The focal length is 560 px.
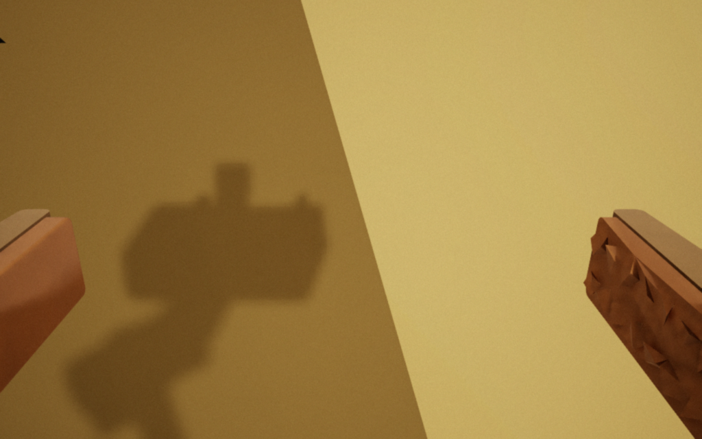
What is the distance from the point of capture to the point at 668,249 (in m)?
0.067

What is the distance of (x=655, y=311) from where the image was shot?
0.206 ft

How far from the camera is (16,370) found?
65 millimetres

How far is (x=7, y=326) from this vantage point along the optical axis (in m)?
0.063

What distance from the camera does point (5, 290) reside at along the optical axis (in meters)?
0.063

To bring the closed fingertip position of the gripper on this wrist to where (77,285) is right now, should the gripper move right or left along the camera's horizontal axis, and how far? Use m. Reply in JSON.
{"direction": "left", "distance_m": 0.036}

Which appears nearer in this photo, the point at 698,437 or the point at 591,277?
the point at 698,437

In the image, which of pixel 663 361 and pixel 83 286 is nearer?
pixel 663 361

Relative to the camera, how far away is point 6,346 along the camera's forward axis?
6.3 cm

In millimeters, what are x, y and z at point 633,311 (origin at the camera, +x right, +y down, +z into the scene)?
(34, 11, 68)

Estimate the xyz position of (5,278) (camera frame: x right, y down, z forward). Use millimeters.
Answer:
(-39, 7, 63)

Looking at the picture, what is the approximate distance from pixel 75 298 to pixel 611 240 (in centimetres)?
7.3

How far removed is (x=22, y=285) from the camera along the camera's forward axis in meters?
0.066

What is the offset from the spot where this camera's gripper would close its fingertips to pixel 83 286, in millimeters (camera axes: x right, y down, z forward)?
(-36, 5, 1)

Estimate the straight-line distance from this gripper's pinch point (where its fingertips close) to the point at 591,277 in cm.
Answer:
3.6

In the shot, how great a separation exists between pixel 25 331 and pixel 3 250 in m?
0.010

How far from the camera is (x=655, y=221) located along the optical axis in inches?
2.92

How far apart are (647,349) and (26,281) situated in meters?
0.072

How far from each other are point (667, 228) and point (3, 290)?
8.0 cm

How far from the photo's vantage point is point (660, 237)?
7.0cm

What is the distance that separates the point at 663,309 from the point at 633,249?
10 mm

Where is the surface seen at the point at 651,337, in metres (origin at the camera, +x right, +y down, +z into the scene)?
(0.034, 0.013, 0.064)
